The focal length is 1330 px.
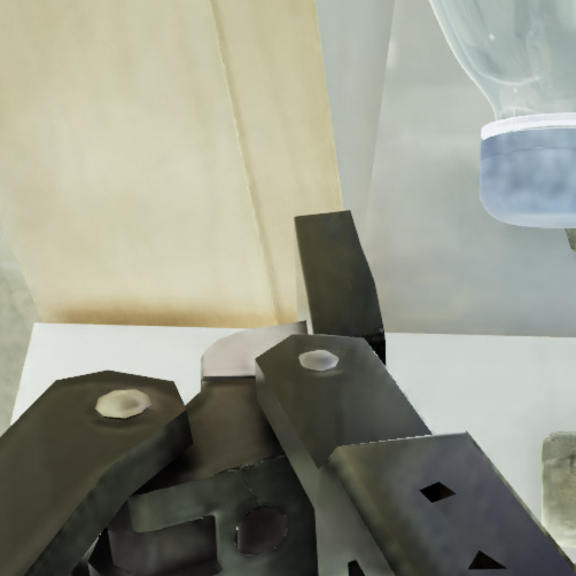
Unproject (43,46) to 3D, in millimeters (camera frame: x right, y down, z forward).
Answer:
(-40, -40, 219)

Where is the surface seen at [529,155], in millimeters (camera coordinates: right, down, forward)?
(42, -23, 234)

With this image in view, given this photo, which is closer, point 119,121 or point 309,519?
point 309,519

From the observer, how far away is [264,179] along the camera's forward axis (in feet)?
0.773

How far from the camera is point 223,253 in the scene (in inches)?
9.91

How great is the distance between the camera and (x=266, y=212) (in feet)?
0.794

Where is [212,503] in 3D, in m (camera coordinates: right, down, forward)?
(-0.007, 0.019, 0.119)

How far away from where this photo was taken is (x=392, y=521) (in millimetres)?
93

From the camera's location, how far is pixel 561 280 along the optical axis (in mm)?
274

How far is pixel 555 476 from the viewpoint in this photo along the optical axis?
9.18 inches

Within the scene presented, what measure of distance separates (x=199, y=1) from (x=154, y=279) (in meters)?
0.069

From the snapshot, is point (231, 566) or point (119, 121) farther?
point (119, 121)

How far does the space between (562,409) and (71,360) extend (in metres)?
0.096

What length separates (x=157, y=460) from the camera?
11.6cm

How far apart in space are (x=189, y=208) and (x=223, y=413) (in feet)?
0.394

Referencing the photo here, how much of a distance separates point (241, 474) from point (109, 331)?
0.150 metres

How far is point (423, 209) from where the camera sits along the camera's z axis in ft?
0.959

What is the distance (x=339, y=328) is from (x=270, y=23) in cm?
8.8

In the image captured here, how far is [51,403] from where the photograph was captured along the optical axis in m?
0.119
